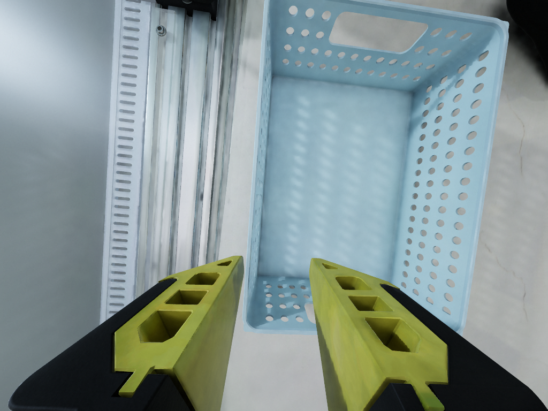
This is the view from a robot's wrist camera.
quick q: pixel 341,89 under 16 cm from the cam?
(A) No (B) Yes
A
quick q: the light blue basket located at 363,138 under 50 cm from the cam?
(A) No (B) Yes
B
quick q: pixel 244,223 under 31 cm from the cam?
(A) Yes (B) No
A
quick q: pixel 263,84 under 9 cm from the cam?
(A) No (B) Yes
A
quick q: pixel 435,188 under 10 cm from the cam?
(A) Yes (B) No
B
quick q: pixel 224,129 under 10 cm from the cam?
(A) Yes (B) No
B
